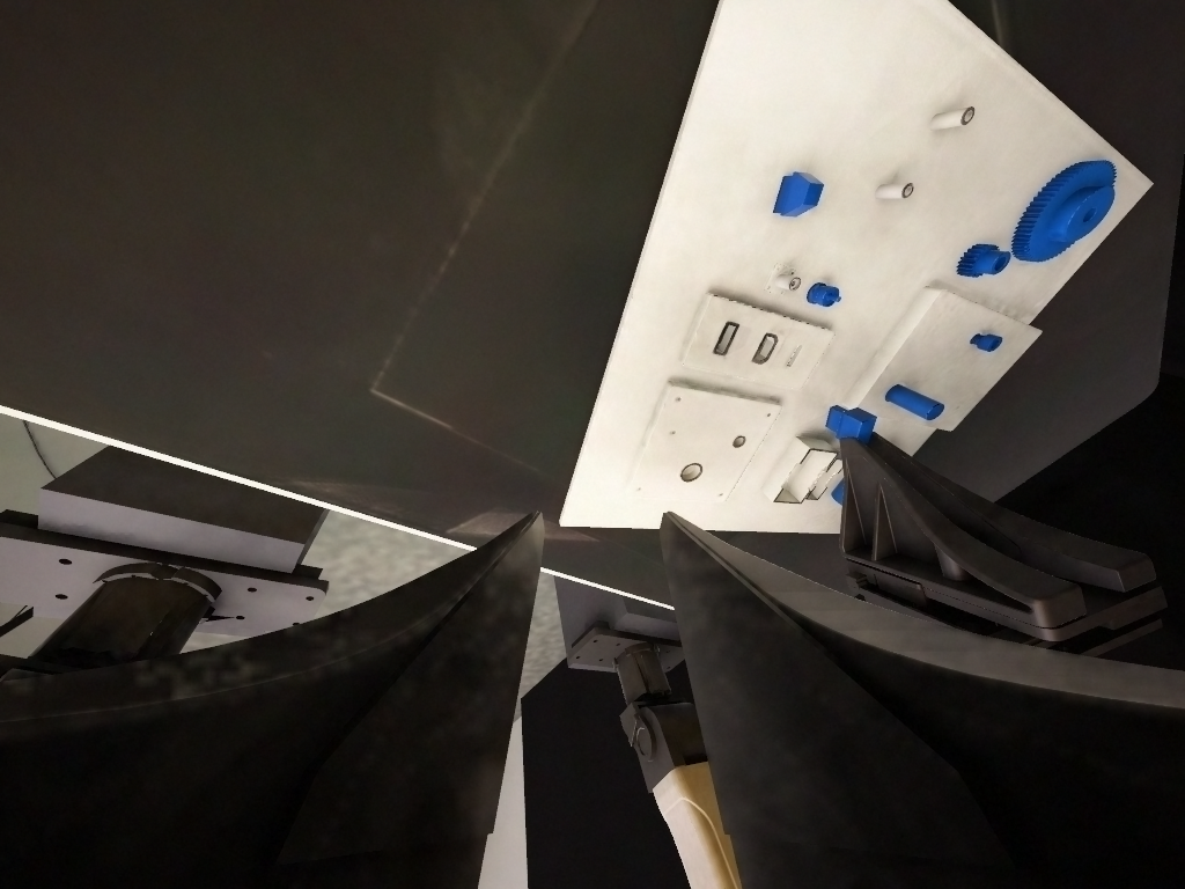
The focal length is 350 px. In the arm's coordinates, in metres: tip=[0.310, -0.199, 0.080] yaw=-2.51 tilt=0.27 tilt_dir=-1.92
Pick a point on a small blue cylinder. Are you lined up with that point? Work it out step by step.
Small blue cylinder: at (902, 392)
Going straight down, the gripper lands at: (545, 355)
Gap right in the picture ≈ 0.299 m
Gap up in the picture ≈ -0.048 m
Picture right, in the arm's axes = (cos(yaw), sin(yaw)) = (cos(-2.51), sin(-2.51)) = (-0.807, -0.590)
Picture up, in the arm's axes = (-sin(yaw), cos(yaw)) = (0.590, -0.807)
Move = gap right × picture right + gap up × picture up = 0.299 × (-0.807, -0.590) + (-0.048) × (0.590, -0.807) = (-0.270, -0.138) m
Target = tip + move = (0.310, -0.199) + (-0.270, -0.138) = (0.040, -0.337) m
Distance to move = √((-0.270)² + (-0.138)²) = 0.303 m
Lined up (within 0.02 m)? 0.303 ≥ 0.02, so no
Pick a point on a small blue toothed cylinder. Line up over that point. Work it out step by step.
Small blue toothed cylinder: at (987, 264)
Going straight down, the gripper lands at: (545, 355)
Gap right in the picture ≈ 0.323 m
Gap up in the picture ≈ 0.050 m
Picture right, in the arm's axes = (cos(yaw), sin(yaw)) = (cos(-2.51), sin(-2.51)) = (-0.807, -0.590)
Picture up, in the arm's axes = (-sin(yaw), cos(yaw)) = (0.590, -0.807)
Move = gap right × picture right + gap up × picture up = 0.323 × (-0.807, -0.590) + 0.050 × (0.590, -0.807) = (-0.231, -0.231) m
Target = tip + move = (0.310, -0.199) + (-0.231, -0.231) = (0.079, -0.430) m
Distance to move = √((-0.231)² + (-0.231)²) = 0.327 m
Lined up to begin with (within 0.02 m)? 0.327 ≥ 0.02, so no
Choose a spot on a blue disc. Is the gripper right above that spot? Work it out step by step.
Blue disc: at (1043, 234)
Going straight down, the gripper lands at: (545, 355)
Gap right in the picture ≈ 0.374 m
Gap up in the picture ≈ 0.067 m
Picture right, in the arm's axes = (cos(yaw), sin(yaw)) = (cos(-2.51), sin(-2.51)) = (-0.807, -0.590)
Picture up, in the arm's axes = (-sin(yaw), cos(yaw)) = (0.590, -0.807)
Move = gap right × picture right + gap up × picture up = 0.374 × (-0.807, -0.590) + 0.067 × (0.590, -0.807) = (-0.262, -0.275) m
Target = tip + move = (0.310, -0.199) + (-0.262, -0.275) = (0.048, -0.474) m
Distance to move = √((-0.262)² + (-0.275)²) = 0.380 m
Lined up (within 0.02 m)? 0.380 ≥ 0.02, so no
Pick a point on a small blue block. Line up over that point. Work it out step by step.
Small blue block: at (803, 191)
Going straight down, the gripper lands at: (545, 355)
Gap right in the picture ≈ 0.147 m
Gap up in the picture ≈ 0.092 m
Picture right, in the arm's axes = (cos(yaw), sin(yaw)) = (cos(-2.51), sin(-2.51)) = (-0.807, -0.590)
Picture up, in the arm's axes = (-sin(yaw), cos(yaw)) = (0.590, -0.807)
Move = gap right × picture right + gap up × picture up = 0.147 × (-0.807, -0.590) + 0.092 × (0.590, -0.807) = (-0.064, -0.161) m
Target = tip + move = (0.310, -0.199) + (-0.064, -0.161) = (0.246, -0.360) m
Distance to move = √((-0.064)² + (-0.161)²) = 0.173 m
Lined up to begin with (within 0.02 m)? 0.173 ≥ 0.02, so no
